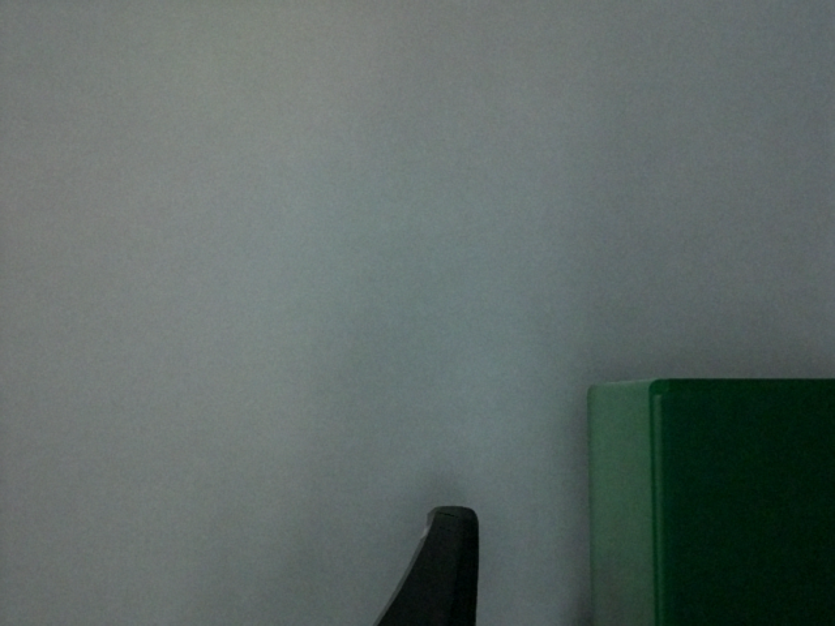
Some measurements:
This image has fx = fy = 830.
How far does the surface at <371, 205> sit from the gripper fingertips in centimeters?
8.5 centimeters
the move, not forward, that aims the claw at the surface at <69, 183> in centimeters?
11.4 centimeters to the left; 4.4 centimeters up
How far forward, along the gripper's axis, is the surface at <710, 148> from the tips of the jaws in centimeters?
4.9 centimeters
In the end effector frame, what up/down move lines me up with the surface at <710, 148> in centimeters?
5.1 centimeters up
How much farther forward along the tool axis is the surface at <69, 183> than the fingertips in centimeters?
4.8 centimeters
